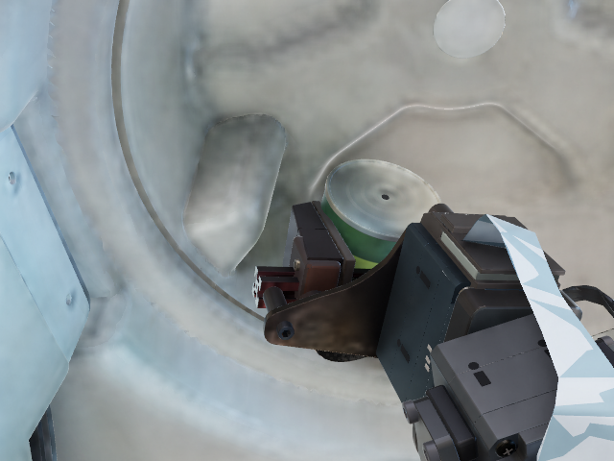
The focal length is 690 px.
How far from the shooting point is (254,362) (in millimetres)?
264

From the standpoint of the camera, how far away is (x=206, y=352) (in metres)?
0.254

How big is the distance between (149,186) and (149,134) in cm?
1.7

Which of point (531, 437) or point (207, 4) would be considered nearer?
point (531, 437)

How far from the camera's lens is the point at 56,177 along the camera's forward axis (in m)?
0.199

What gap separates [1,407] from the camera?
0.583 feet

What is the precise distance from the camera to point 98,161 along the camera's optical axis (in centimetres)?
20.3

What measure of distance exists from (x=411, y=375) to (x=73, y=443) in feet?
0.437

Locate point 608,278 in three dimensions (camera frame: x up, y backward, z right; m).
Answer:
(-0.019, -0.285, 0.124)

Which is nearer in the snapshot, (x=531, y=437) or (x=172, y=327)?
(x=531, y=437)

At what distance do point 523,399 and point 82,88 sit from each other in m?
0.135

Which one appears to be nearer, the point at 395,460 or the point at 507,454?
the point at 507,454

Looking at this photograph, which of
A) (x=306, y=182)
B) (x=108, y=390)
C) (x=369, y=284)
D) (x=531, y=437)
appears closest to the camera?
(x=531, y=437)

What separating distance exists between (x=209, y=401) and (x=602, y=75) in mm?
193

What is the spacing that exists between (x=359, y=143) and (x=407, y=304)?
5.03 inches

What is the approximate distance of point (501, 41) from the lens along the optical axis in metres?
0.261

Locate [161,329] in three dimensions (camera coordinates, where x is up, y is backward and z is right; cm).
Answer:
(-3.4, -24.1, -5.0)

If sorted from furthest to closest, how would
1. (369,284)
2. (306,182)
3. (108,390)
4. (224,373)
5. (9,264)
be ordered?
(306,182)
(224,373)
(108,390)
(369,284)
(9,264)

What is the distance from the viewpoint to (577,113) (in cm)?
28.2

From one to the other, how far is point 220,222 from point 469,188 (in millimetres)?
131

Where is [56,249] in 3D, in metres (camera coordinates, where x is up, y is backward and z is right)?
(-0.005, -0.200, -0.072)

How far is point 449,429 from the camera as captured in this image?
14.0cm

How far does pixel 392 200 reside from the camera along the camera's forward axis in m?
0.247
